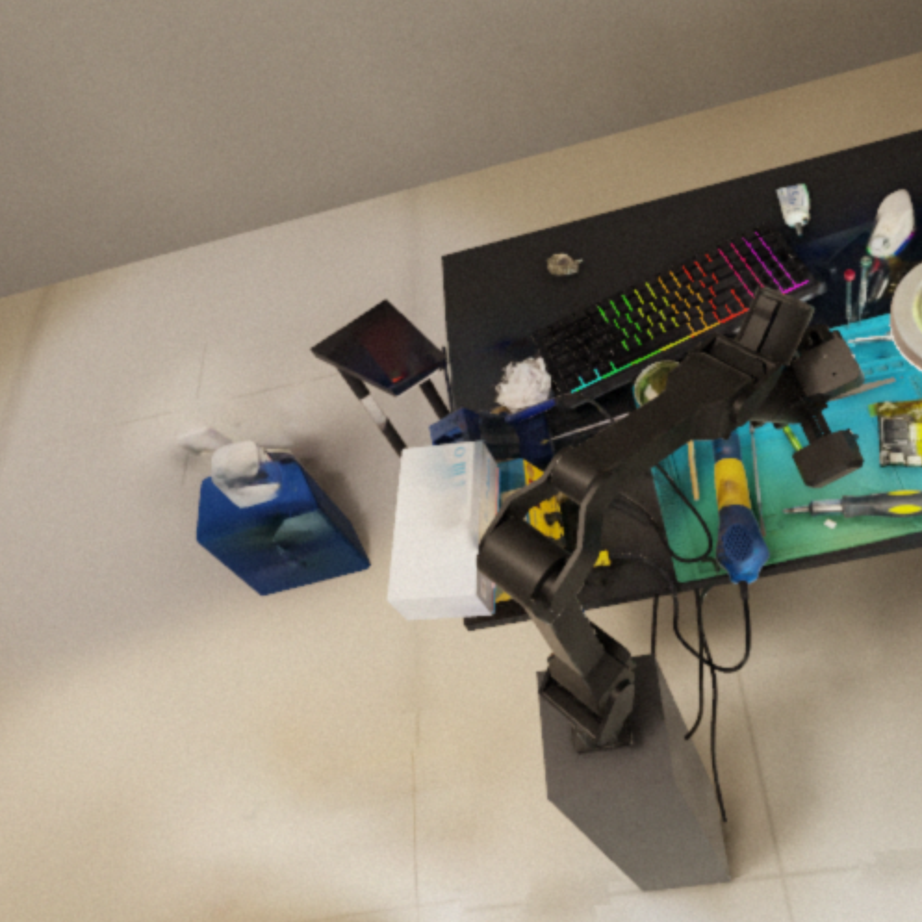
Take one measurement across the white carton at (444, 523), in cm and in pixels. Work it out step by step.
Physical size ≈ 20.1 cm
Edge pixels: (440, 617), (448, 443)
Size in pixels = √((448 − 440)² + (617 − 443)²) = 174 px
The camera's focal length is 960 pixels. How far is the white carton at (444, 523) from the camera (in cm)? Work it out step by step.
Distance = focal length × physical size / size in pixels = 960 × 20.1 / 174 = 110.9 cm
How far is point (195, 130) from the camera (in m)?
2.540
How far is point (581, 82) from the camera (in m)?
2.483
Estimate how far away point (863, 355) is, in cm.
124.7
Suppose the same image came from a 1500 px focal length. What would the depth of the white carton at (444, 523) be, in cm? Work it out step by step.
Distance = focal length × physical size / size in pixels = 1500 × 20.1 / 174 = 173.3 cm
